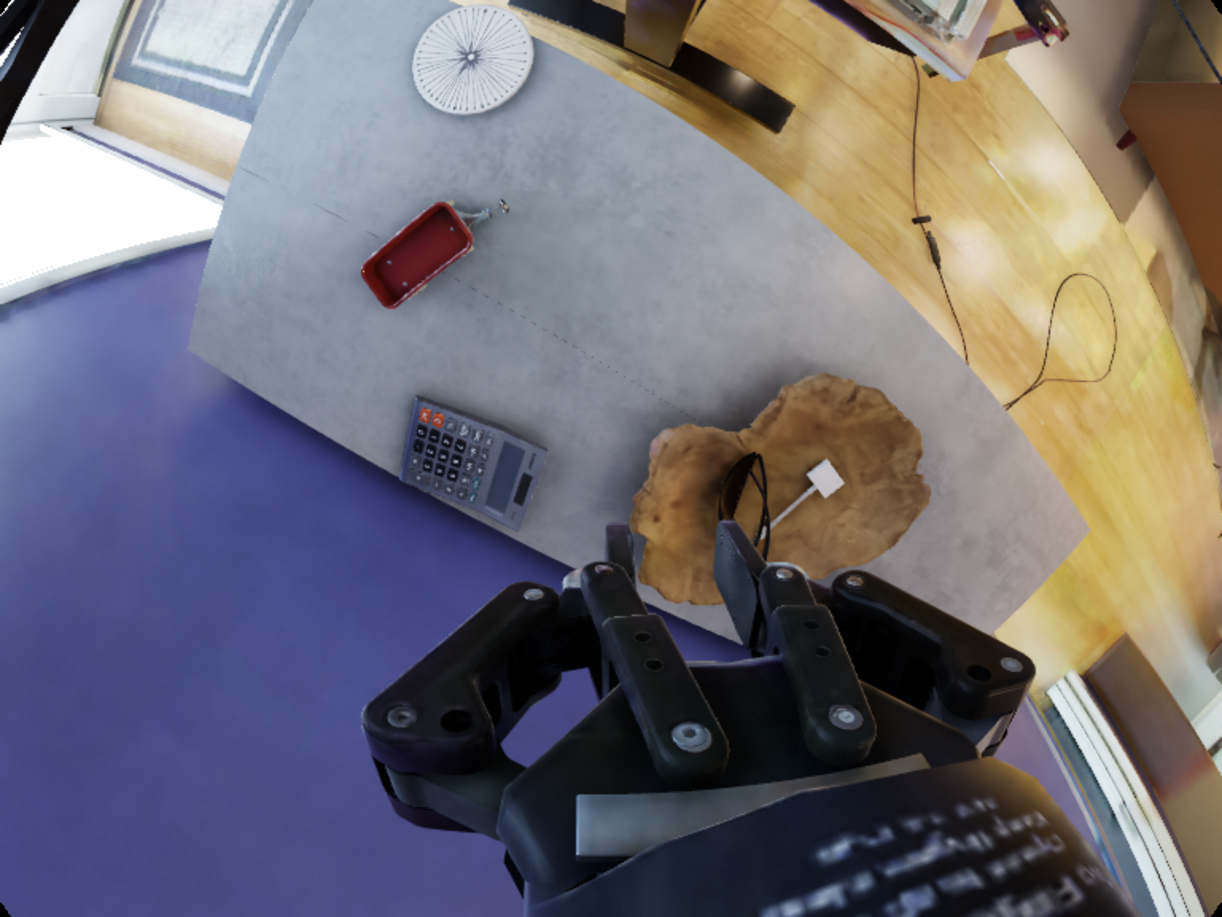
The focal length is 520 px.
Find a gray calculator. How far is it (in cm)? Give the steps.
Location: (484, 451)
Endpoints: (407, 433), (534, 488)
Span in pixels = √((534 − 407)² + (488 − 433)²) = 138 px
True span ≈ 14.0 cm
Depth = focal length × true span / span in pixels = 520 × 14.0 / 138 = 52.8 cm
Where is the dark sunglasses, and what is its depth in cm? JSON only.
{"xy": [732, 499], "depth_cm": 47.6}
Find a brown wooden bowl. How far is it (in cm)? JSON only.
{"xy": [844, 430], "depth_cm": 46.7}
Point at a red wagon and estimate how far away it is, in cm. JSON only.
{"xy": [447, 234], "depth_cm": 38.9}
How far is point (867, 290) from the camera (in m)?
0.43
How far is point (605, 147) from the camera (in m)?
0.38
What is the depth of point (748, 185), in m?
0.39
